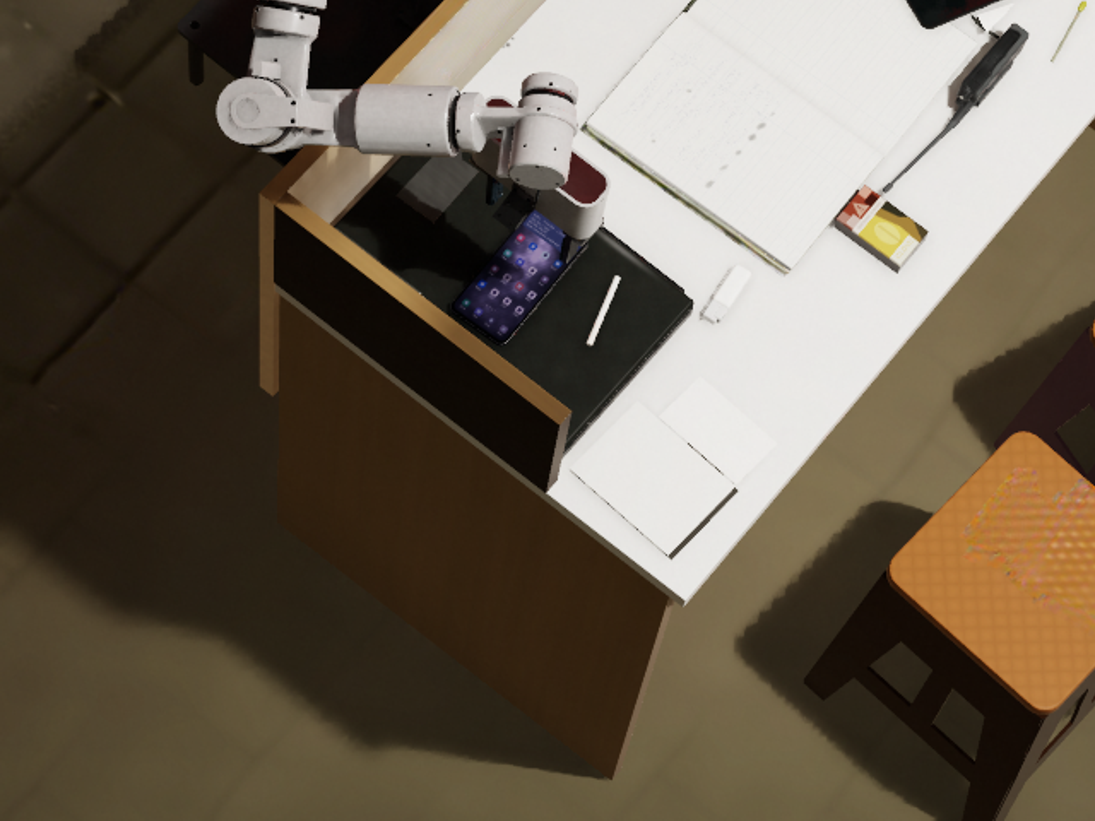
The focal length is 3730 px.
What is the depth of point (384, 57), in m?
4.82
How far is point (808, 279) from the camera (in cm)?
423.7
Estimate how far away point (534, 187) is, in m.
3.73
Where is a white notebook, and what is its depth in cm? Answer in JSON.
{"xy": [772, 21], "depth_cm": 435.1}
